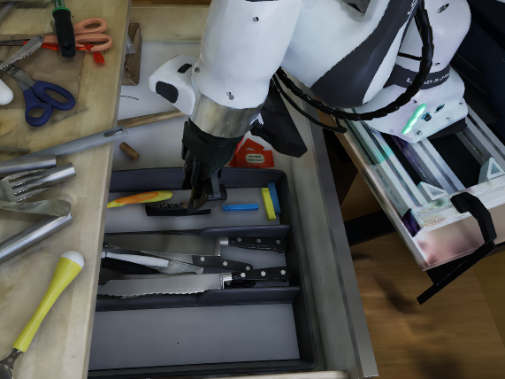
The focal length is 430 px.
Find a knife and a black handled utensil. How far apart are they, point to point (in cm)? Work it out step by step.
Knife: at (152, 285), depth ≈ 67.0 cm
Black handled utensil: at (124, 267), depth ≈ 70.3 cm
Difference across the image ≈ 5.5 cm
Depth difference = 70.3 - 67.0 = 3.3 cm
Straight-line distance = √(difference across the image² + depth difference²) = √(5.5² + 3.3²) = 6.4 cm
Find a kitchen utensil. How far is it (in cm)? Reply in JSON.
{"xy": [17, 165], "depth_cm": 57.0}
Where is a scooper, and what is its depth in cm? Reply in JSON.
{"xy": [59, 280], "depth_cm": 48.8}
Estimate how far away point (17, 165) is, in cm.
57.0
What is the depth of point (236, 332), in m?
0.67
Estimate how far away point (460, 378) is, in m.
1.31
